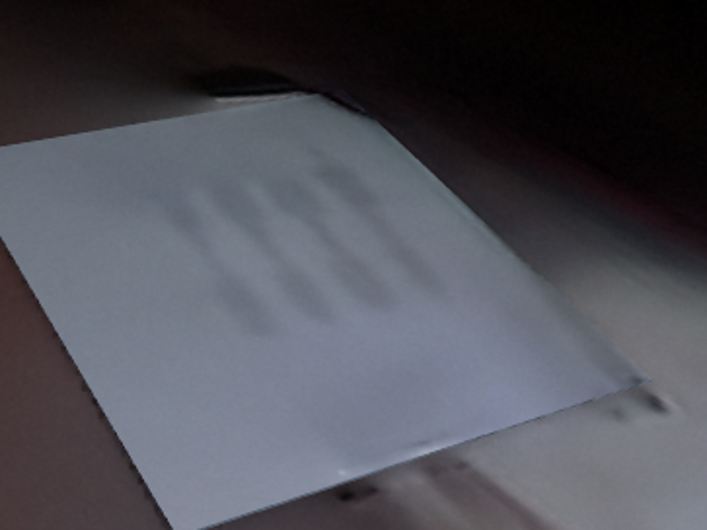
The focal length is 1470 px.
- lens-to-white paper sheet at (400, 332) distance: 58.4 centimeters
- which farther the spot at (108, 131) vs the spot at (314, 343): the spot at (108, 131)
- lens-to-spot at (12, 2) distance: 82.8 centimeters
- excess range of the spot at (271, 100) relative to the spot at (82, 225): 12.5 centimeters
- Euclidean the spot at (633, 262)–the white paper sheet at (400, 332): 12.7 centimeters
- the spot at (244, 497) observed depth: 49.1 centimeters
